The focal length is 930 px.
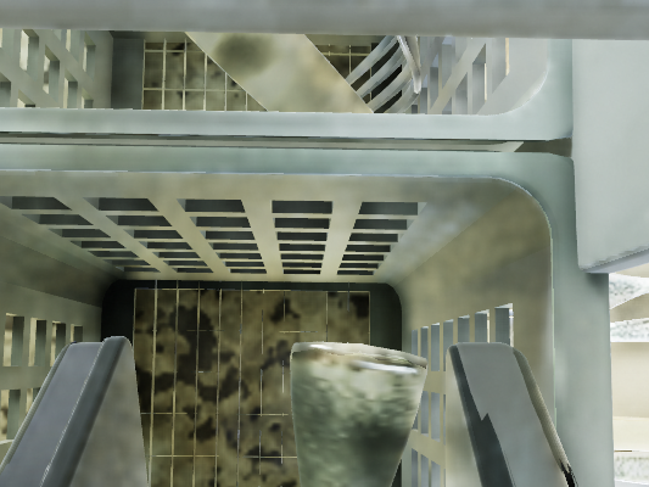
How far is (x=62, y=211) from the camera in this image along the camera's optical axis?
141 millimetres

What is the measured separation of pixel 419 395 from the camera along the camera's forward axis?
10.6 cm

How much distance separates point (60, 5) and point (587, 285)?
0.087 meters

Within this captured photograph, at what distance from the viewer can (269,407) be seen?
0.810 ft

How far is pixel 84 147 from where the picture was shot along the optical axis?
10.6 cm

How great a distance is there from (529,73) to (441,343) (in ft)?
0.248

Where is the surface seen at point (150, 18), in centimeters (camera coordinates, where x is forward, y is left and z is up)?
(2.9, 0.5, 0.7)

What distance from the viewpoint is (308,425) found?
0.372 feet

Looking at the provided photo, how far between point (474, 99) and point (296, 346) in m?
0.073

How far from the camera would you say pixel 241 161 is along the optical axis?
0.107 m

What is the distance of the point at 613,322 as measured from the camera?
0.371m

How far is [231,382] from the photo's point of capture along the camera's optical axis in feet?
0.812

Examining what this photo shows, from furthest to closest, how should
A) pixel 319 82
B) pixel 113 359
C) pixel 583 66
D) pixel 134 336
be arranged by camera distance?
pixel 134 336 > pixel 319 82 > pixel 583 66 > pixel 113 359

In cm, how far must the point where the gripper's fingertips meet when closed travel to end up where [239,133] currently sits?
3.4

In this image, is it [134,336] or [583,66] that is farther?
[134,336]

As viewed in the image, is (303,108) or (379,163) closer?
(379,163)

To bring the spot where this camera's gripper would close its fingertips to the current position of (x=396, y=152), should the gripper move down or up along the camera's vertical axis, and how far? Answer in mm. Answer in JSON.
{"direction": "up", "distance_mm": 30}

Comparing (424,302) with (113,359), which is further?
(424,302)

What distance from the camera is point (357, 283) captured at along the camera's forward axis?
0.811 ft

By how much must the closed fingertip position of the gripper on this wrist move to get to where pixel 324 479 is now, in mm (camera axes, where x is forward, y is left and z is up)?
(24, -3, -11)

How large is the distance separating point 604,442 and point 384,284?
145 mm

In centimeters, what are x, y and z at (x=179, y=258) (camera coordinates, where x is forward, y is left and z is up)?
(20.0, 3.1, -0.3)

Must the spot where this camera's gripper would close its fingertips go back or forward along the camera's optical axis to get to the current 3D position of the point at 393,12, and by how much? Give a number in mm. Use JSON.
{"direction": "back", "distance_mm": 68}

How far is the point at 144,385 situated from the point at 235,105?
80 millimetres

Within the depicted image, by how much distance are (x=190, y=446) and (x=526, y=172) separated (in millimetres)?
162

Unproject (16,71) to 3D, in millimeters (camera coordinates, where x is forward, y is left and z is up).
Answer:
(175, 58, 32)

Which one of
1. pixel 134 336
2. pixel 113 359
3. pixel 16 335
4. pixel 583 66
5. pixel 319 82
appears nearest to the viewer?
pixel 113 359
